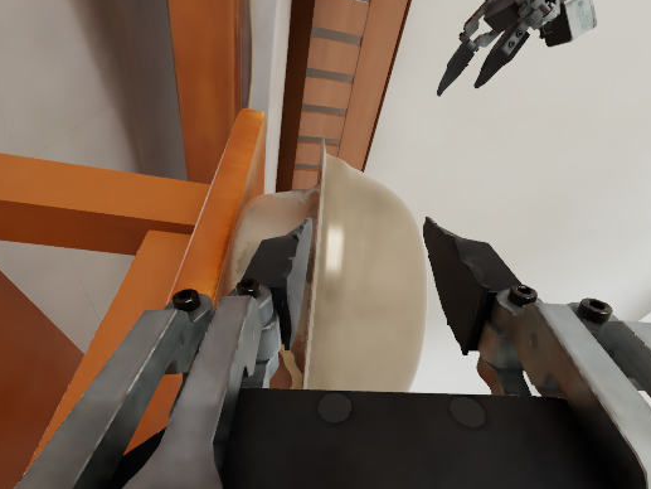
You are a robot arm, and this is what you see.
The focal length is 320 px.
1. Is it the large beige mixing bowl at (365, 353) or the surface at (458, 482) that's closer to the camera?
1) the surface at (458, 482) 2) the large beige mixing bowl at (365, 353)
1
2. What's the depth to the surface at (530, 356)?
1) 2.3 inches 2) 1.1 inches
1
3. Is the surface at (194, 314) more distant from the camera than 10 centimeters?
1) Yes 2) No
2
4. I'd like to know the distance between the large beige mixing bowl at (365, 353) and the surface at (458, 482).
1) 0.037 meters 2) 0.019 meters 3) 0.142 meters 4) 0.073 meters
3
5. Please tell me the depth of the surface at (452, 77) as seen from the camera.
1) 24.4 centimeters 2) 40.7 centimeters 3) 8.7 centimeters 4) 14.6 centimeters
2
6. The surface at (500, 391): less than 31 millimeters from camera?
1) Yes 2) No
2
